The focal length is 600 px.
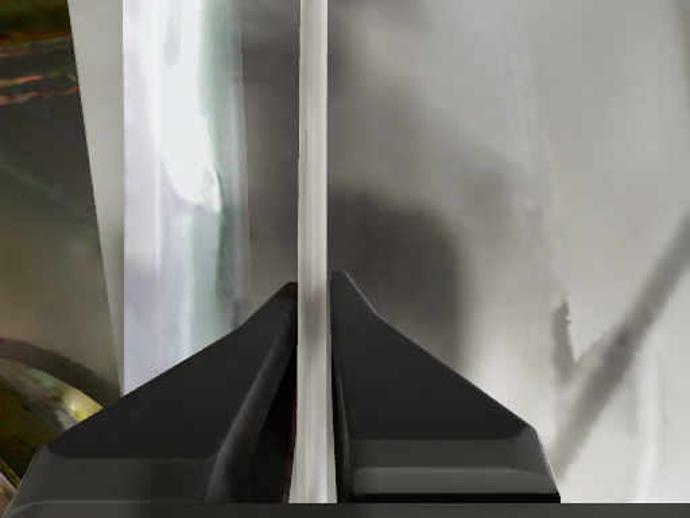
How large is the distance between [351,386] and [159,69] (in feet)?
0.402

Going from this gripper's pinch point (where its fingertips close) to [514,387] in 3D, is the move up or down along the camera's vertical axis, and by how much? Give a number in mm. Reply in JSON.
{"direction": "down", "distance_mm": 30}

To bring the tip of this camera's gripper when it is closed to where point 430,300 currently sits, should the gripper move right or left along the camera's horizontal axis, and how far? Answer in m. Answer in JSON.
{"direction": "right", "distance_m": 0.033}

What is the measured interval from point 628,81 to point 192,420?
0.186 meters

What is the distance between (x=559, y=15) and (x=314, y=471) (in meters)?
0.168

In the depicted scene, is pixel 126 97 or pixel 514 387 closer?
pixel 126 97

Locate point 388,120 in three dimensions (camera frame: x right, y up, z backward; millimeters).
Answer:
(14, 45, -194)

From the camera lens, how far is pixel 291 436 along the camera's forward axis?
0.386ft

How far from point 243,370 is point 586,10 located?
0.181 meters

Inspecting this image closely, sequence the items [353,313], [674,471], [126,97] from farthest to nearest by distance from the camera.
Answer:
[674,471], [126,97], [353,313]

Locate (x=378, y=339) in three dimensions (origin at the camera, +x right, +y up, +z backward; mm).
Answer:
(5, -11, -85)

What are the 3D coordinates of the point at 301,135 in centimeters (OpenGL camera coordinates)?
(-0.9, 2.5, -12.1)

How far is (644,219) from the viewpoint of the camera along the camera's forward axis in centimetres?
18.9

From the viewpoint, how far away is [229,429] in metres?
0.065

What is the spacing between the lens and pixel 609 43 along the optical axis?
198 millimetres

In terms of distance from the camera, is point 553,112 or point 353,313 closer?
point 353,313

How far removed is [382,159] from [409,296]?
0.146ft

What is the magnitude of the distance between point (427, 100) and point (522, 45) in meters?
0.037

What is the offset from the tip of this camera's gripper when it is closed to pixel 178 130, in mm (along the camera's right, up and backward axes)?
(-40, 45, -31)

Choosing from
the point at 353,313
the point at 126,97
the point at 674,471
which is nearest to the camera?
the point at 353,313

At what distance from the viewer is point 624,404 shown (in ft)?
0.592

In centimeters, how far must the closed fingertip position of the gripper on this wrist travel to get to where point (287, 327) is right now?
2.8

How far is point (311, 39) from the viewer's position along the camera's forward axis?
122 mm

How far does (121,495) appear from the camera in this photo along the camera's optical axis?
0.182 ft

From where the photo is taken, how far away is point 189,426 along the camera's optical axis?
6.5cm

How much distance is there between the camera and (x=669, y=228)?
18.8 cm

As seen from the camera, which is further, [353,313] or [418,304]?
[418,304]
